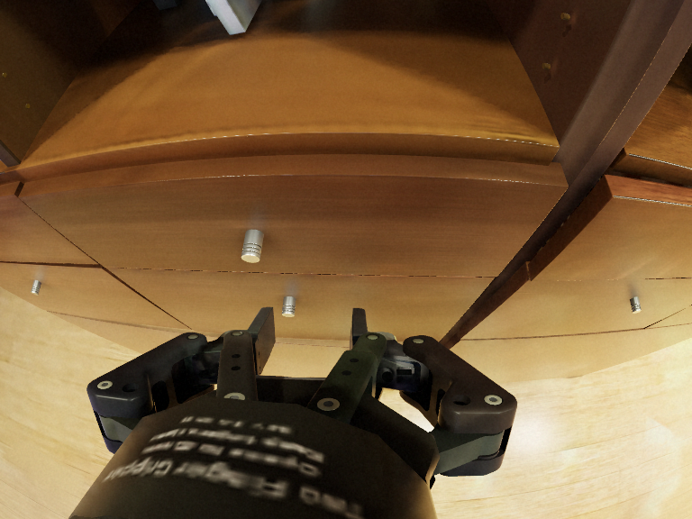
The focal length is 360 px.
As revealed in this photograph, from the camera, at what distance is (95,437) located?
1.05 m

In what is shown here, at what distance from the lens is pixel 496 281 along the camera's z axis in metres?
0.32

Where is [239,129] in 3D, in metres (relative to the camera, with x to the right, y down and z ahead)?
(-0.051, -0.063, 0.160)

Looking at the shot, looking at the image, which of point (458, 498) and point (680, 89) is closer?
point (680, 89)

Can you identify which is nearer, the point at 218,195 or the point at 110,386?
the point at 110,386

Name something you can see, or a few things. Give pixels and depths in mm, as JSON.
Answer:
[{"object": "drawer", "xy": [383, 219], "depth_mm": 198}]

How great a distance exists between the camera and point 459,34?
194mm

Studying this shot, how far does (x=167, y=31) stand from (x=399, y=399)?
1.14 metres

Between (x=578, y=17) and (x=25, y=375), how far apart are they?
2015 mm

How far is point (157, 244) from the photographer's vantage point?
238 millimetres

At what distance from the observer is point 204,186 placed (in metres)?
0.17

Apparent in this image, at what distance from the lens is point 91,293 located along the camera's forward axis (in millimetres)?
364

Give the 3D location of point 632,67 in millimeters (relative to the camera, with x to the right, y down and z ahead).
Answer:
(121, -81, 102)

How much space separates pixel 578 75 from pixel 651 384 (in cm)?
158.4

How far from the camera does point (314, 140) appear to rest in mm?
161

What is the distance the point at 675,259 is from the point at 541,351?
0.40m

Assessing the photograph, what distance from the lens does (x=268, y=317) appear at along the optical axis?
0.578 feet

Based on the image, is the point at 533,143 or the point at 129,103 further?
the point at 129,103
